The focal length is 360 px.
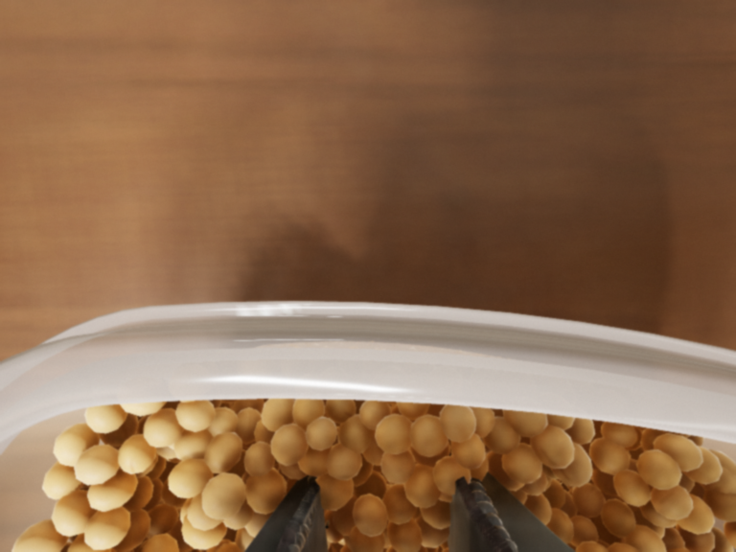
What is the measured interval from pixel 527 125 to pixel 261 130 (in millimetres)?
85

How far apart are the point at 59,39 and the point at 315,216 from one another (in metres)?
0.097

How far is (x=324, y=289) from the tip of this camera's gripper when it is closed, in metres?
0.059

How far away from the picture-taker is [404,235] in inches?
4.62

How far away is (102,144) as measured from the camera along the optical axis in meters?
0.116

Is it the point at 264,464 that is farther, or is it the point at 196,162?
the point at 196,162

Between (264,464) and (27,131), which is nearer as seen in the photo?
(264,464)

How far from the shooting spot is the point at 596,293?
0.118 metres

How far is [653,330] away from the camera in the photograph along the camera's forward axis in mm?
119

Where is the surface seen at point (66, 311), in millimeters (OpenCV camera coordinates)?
(-99, 12, 119)

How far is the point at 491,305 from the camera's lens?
118 mm

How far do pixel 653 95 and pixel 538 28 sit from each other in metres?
0.042

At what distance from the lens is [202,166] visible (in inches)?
4.58

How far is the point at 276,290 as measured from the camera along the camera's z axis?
0.389 feet

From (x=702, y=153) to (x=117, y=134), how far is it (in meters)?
0.186

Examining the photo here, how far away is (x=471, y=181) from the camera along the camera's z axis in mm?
116

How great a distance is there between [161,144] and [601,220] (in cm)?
14.3

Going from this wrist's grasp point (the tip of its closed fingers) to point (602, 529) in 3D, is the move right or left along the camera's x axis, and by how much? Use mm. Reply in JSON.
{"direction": "right", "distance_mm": 45}

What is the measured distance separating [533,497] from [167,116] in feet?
0.470

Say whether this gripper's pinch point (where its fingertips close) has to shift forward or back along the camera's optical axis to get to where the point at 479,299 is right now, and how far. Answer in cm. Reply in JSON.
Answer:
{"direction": "forward", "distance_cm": 3.3}

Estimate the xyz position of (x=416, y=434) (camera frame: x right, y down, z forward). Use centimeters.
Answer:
(0.8, 2.7, 6.3)

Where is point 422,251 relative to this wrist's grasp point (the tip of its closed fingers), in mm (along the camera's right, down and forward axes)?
(14, -57, 32)

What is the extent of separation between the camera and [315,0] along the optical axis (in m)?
0.113

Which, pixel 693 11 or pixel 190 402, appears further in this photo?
pixel 693 11

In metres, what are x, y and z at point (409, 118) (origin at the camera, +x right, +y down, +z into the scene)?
(0.013, -0.050, 0.115)
